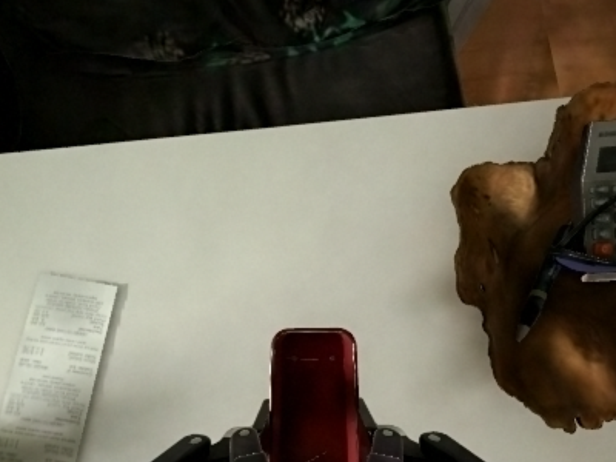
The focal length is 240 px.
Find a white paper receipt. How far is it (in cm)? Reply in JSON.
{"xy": [36, 461], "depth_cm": 21.2}
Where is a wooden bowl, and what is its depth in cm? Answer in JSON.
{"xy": [602, 350], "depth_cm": 19.2}
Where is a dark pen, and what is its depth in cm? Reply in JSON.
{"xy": [530, 305], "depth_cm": 20.6}
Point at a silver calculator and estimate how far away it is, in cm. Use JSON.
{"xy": [615, 159], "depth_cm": 21.2}
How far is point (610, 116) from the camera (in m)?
0.213
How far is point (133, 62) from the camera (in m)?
0.499
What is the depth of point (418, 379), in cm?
22.6
